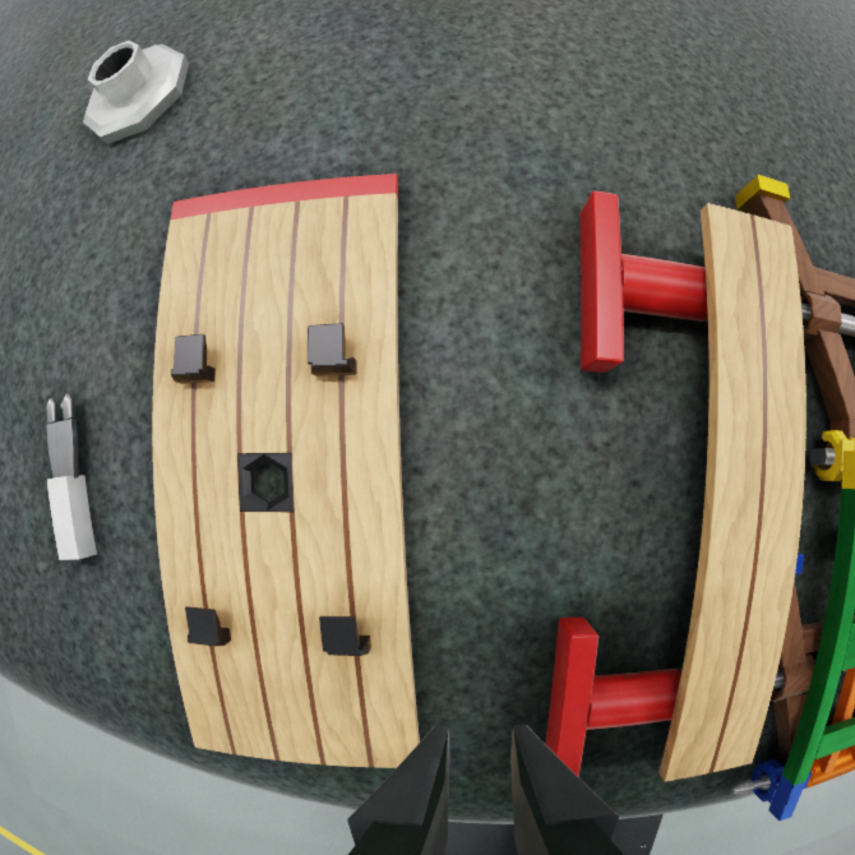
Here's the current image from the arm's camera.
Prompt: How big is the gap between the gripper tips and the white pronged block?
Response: 13.4 centimeters

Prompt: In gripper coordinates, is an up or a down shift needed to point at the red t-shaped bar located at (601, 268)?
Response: up

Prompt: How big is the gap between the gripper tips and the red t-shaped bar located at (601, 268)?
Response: 11.7 centimeters

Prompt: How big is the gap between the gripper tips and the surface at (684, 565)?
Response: 8.4 centimeters

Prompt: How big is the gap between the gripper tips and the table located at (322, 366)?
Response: 9.4 centimeters

